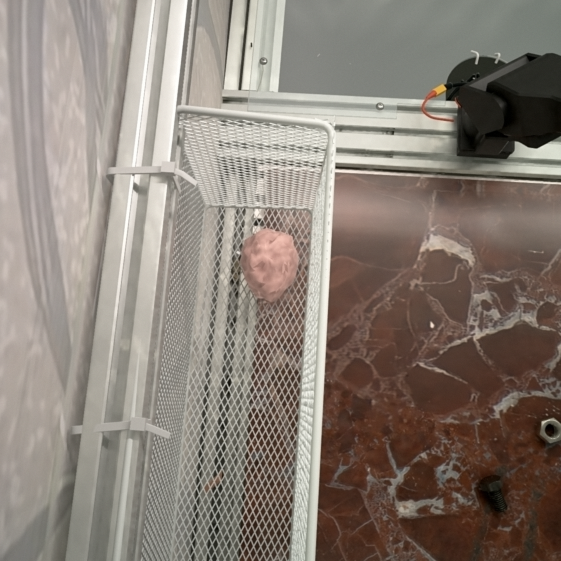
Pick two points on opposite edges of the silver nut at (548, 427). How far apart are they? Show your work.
Physical span ≈ 2.6 cm
Edge pixels: (548, 417), (548, 443)
Span in the image = 443 − 417 = 26 px
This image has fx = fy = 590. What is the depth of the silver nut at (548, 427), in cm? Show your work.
Depth = focal length × physical span ÷ span in the image = 590 × 2.6 ÷ 26 = 59.0 cm
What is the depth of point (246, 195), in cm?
46.1
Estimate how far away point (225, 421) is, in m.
0.689
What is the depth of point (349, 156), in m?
0.708
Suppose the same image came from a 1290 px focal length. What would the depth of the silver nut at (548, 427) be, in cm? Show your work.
Depth = focal length × physical span ÷ span in the image = 1290 × 2.6 ÷ 26 = 129.0 cm
